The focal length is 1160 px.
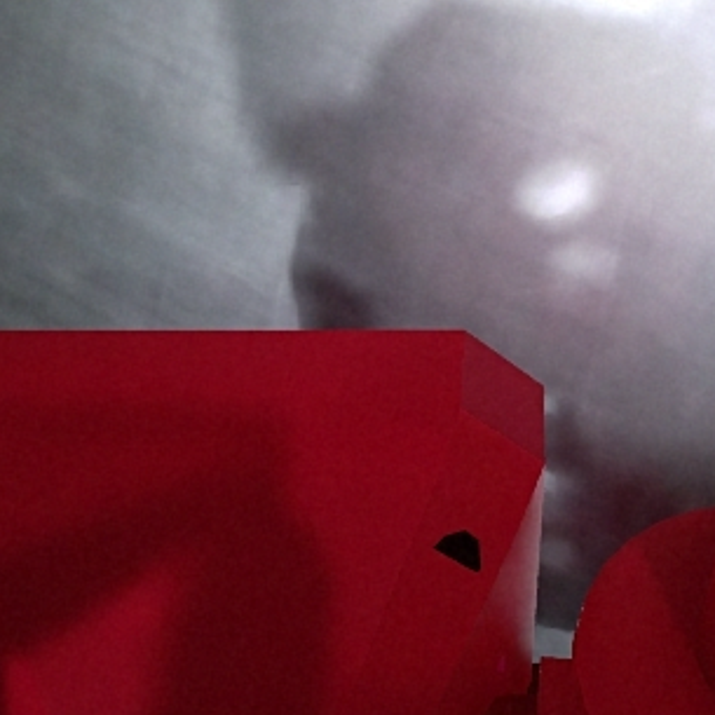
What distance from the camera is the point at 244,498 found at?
0.065 meters

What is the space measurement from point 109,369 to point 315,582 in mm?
17

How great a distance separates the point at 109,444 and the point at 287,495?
0.010 metres

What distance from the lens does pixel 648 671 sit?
0.226 ft

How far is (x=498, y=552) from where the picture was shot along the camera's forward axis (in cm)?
6.7

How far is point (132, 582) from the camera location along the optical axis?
0.217ft

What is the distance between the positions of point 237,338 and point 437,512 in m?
0.016

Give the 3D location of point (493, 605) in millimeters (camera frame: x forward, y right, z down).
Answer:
(69, 8, 15)

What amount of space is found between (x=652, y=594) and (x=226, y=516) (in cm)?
2.7

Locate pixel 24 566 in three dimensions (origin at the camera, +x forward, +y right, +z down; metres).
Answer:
(0.067, -0.018, 0.011)

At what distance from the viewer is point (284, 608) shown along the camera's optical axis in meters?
0.065

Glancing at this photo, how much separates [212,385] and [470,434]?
0.015 metres

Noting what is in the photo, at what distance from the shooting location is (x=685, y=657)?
69 mm

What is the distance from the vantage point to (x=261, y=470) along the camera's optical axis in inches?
2.58

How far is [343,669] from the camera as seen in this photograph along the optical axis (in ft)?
0.213

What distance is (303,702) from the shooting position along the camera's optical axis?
0.065 m

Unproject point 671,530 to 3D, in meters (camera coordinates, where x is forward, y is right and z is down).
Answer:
(0.076, 0.021, 0.012)
